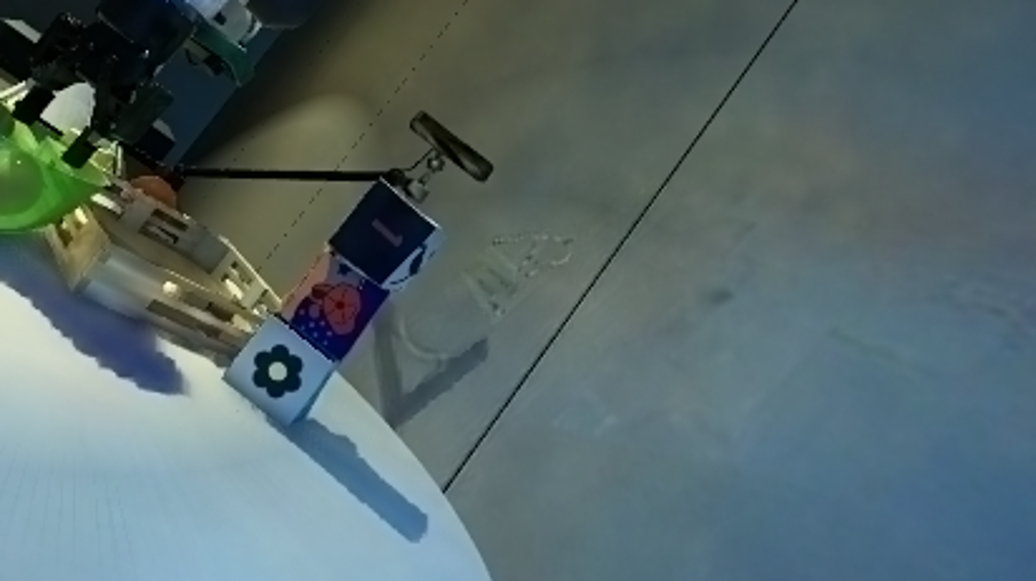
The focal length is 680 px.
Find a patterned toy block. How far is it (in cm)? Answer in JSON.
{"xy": [330, 290], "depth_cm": 64.2}
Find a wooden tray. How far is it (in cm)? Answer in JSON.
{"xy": [129, 280], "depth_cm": 60.7}
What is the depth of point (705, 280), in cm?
106.1
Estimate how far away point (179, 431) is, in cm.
48.7
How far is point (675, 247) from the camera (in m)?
1.145
